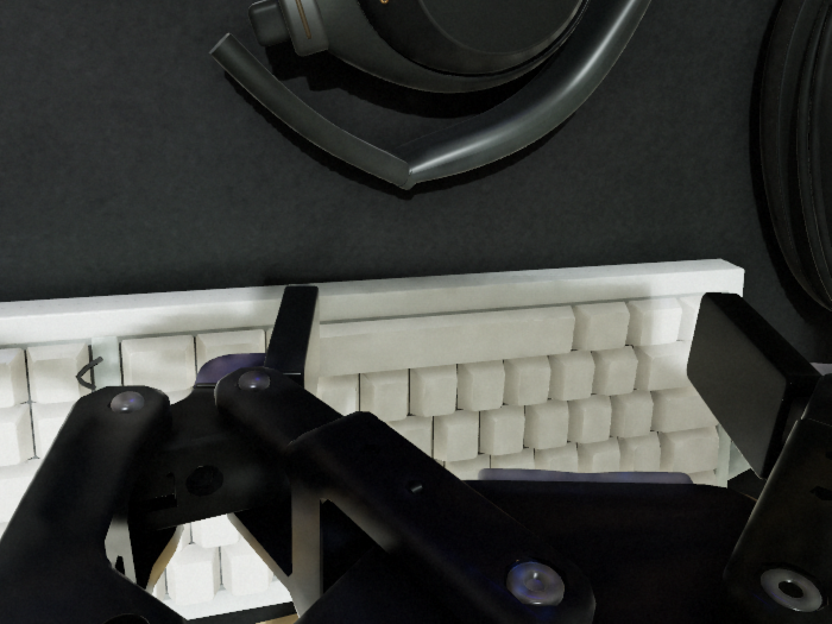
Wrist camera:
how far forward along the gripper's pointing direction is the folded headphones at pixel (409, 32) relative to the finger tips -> 6.3 cm
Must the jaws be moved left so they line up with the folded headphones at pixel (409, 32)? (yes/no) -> yes
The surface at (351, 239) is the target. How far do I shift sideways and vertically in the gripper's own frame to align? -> left 4.0 cm, down 2.0 cm
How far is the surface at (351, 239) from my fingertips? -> 10.8 cm
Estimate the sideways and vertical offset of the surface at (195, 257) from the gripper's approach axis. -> left 9.4 cm, down 2.1 cm
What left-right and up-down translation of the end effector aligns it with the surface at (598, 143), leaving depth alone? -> right 5.6 cm, up 0.9 cm
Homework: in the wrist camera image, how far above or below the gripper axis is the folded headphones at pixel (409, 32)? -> up 5.6 cm
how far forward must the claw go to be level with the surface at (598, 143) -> 13.0 cm
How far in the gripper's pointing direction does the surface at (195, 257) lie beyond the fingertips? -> 8.3 cm
